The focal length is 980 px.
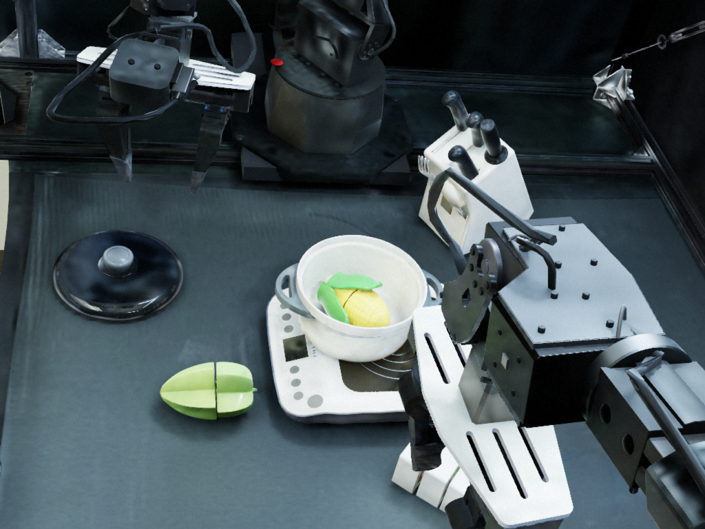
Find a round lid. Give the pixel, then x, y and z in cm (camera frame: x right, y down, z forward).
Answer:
[138, 271], at (-20.4, 0.6, 92.9)

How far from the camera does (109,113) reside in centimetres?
84.5

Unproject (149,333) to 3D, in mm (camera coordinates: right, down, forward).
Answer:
(-186, 63, 896)

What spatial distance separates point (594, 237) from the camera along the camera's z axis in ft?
1.48

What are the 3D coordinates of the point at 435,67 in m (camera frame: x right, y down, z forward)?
(0.108, -0.255, 1.272)

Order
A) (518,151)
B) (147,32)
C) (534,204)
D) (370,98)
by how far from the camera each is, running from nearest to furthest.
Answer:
(147,32) → (370,98) → (534,204) → (518,151)

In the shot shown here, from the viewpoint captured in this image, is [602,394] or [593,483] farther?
[593,483]

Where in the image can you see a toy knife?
[472,171]

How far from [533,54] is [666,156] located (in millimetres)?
217

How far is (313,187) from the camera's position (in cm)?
108.6

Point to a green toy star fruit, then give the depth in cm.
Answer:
(228, 379), 81.5 cm

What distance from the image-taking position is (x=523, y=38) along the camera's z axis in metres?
1.25

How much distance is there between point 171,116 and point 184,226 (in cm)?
19.1

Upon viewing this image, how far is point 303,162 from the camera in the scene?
105.5 cm

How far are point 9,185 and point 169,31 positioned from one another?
0.31 m

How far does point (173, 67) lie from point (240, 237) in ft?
0.92

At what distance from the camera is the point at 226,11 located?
1.20 meters

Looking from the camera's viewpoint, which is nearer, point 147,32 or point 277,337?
point 147,32

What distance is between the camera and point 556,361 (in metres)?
0.37

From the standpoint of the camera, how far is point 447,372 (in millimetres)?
560
